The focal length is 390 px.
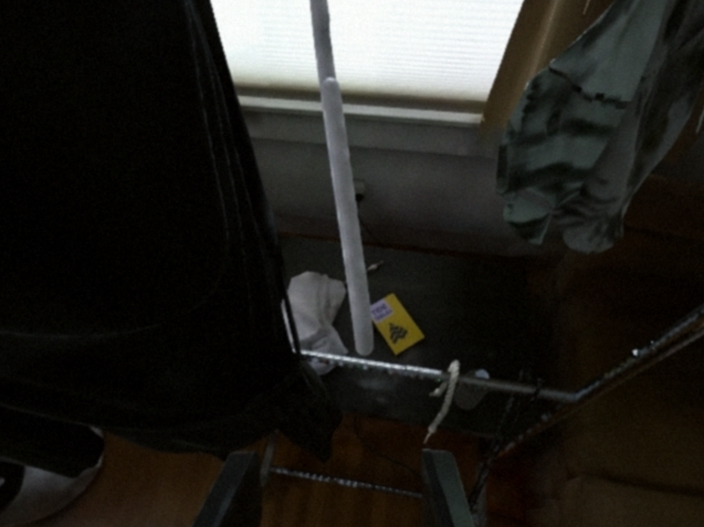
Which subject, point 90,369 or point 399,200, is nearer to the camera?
point 90,369

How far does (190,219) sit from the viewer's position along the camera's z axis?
0.36m

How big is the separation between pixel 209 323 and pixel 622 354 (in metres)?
1.16

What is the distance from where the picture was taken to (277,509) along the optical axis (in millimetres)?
1351

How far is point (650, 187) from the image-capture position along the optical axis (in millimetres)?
1151

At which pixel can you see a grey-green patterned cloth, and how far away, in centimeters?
(634, 59), 16.9 centimeters

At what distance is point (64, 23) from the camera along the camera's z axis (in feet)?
0.85

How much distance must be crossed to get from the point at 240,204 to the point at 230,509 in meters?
0.48

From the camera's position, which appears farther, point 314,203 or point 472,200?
point 314,203

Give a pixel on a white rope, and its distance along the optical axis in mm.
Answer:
(450, 391), 684 mm

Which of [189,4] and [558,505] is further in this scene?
[558,505]

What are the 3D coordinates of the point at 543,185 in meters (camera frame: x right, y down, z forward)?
(0.121, -0.050, 0.242)

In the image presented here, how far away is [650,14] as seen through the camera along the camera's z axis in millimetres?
156

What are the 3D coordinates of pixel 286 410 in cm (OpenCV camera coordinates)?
(-12.5, 28.3, 76.8)

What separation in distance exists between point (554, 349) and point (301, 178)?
118.0 cm

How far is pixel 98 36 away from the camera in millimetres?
276

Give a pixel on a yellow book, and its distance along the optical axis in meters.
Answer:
[385,314], 1.209 meters

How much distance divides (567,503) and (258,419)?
0.81 meters

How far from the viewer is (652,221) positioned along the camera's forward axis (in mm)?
1171

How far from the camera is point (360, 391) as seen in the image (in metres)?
1.10
